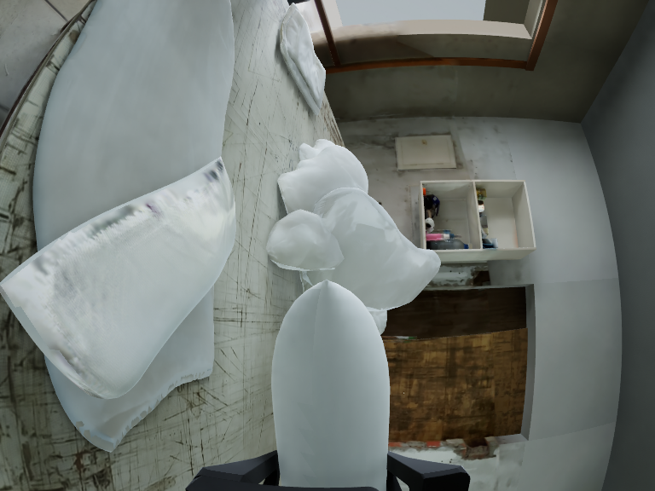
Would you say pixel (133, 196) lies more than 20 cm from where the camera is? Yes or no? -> yes
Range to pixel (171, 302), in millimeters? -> ~295 mm
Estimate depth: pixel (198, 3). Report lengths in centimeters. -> ~37.9 cm
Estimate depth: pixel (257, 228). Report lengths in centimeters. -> ~66.9 cm
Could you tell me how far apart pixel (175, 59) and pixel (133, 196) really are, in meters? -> ~0.220 m
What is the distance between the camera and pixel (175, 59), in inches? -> ~14.0 in
